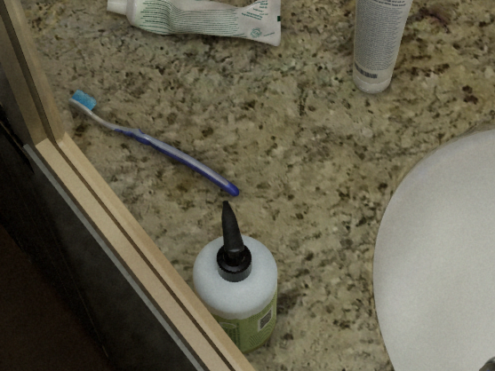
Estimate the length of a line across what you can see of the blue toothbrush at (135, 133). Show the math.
Physical size ≈ 18.2 cm
Endpoints: (73, 96), (238, 195)
Apparent size = sqrt((238 - 73)^2 + (195 - 96)^2) = 192 px
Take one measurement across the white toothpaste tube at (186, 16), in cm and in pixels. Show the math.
Physical size ≈ 14.4 cm
Endpoints: (126, 15), (279, 19)
Apparent size = sqrt((279 - 126)^2 + (19 - 15)^2) = 153 px
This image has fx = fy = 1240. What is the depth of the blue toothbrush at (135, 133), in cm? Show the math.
Distance from the camera = focal length * physical size / apparent size = 1240 * 18.2 / 192 = 117.5 cm
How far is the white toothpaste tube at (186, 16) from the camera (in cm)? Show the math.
Distance from the camera = focal length * physical size / apparent size = 1240 * 14.4 / 153 = 116.7 cm
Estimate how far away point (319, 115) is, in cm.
115.5
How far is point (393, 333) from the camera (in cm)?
121.3
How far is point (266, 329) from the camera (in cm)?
103.0
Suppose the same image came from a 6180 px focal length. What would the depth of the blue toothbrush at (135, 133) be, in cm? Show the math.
Distance from the camera = focal length * physical size / apparent size = 6180 * 18.2 / 192 = 585.8 cm
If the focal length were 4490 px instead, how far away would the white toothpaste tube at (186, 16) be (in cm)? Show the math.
Distance from the camera = focal length * physical size / apparent size = 4490 * 14.4 / 153 = 422.6 cm
